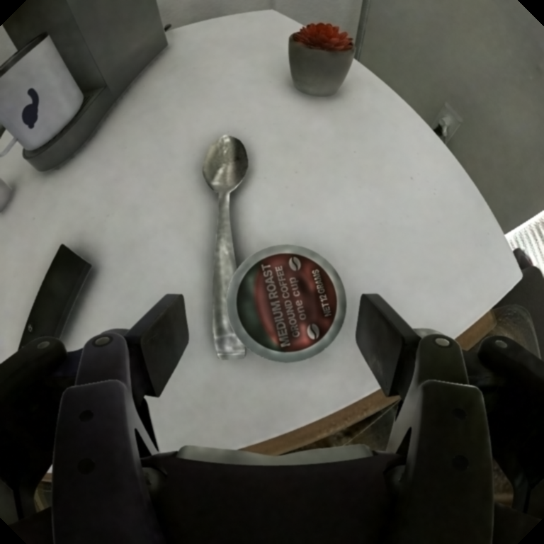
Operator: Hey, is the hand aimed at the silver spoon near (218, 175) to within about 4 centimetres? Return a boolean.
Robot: false
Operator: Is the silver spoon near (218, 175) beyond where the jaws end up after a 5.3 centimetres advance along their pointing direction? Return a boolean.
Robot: true
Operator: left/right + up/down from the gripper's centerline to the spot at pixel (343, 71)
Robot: Needs 6.3 centimetres to the right and 17.0 centimetres up to point at the spot at pixel (343, 71).
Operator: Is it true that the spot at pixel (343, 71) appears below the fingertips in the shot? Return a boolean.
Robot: False.
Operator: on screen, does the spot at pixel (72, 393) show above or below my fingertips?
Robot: The spot at pixel (72, 393) appears below the fingertips in the photo.
